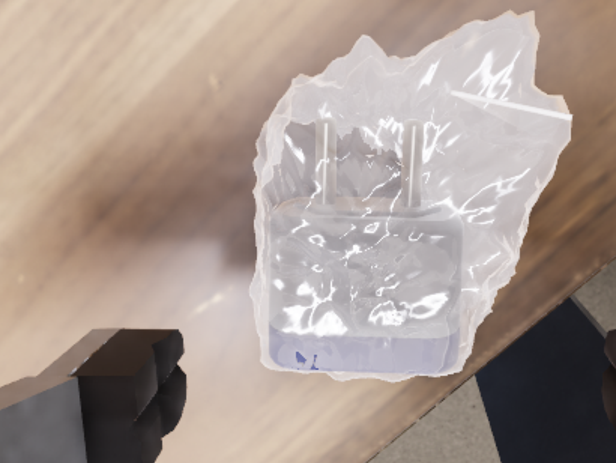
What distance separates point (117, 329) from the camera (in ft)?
0.314

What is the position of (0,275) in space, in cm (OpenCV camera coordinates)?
(-7.7, 0.9, 14.3)

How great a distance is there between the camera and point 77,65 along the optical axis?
0.123m

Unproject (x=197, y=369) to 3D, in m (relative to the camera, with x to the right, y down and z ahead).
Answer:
(-0.027, 0.035, 0.143)

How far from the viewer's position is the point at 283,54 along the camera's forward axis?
114 millimetres

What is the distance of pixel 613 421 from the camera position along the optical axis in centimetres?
8.5

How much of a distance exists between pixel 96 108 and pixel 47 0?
2.7 cm

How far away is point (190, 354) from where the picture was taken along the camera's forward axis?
0.142 meters

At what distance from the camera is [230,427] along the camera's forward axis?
14.7cm

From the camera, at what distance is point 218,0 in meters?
0.112

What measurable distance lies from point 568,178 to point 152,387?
0.098 metres

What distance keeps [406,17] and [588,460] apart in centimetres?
39.4

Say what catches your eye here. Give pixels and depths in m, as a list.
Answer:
- adapter (422, 259): 0.098 m

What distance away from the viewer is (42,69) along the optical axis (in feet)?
0.407

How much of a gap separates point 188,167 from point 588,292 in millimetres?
1079
